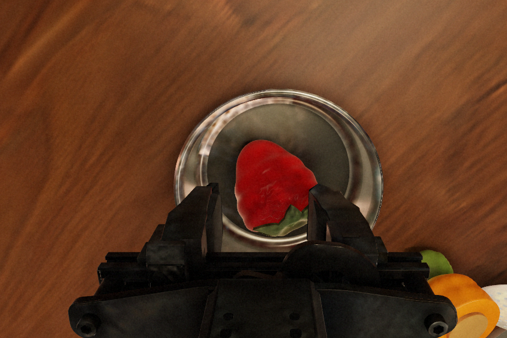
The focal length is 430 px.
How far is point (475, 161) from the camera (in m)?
0.223
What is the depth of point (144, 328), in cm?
11.4
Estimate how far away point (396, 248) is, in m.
0.242
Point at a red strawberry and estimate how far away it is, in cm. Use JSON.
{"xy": [264, 167], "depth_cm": 19.1}
